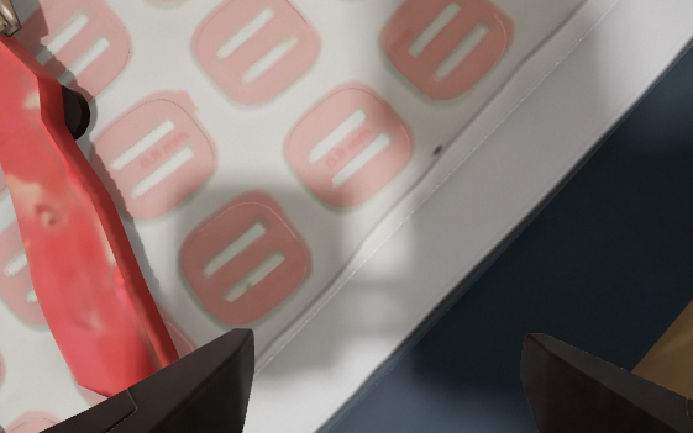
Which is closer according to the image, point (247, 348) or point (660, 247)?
point (247, 348)

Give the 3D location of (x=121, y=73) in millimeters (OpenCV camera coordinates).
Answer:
(-83, -53, 190)

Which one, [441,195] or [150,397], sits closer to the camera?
[150,397]

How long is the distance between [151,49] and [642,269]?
0.201m

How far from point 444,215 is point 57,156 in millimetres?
134

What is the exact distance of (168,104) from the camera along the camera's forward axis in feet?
0.617

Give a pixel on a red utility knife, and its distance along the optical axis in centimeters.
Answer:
(115, 315), 16.5 centimeters

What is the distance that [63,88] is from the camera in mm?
180

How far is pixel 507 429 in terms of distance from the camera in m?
0.187

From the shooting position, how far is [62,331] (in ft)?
0.548

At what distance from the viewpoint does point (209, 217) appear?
0.185 meters

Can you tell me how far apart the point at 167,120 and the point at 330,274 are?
0.082 meters

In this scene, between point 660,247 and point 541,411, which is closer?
point 541,411

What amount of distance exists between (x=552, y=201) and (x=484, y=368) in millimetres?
67

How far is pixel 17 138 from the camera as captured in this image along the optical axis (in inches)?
6.66

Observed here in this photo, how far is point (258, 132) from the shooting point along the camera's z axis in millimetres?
188

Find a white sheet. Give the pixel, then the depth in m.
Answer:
(278,427), 0.183 m

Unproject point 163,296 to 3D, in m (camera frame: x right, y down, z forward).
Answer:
(-0.066, 0.029, 0.183)

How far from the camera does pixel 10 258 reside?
0.607ft
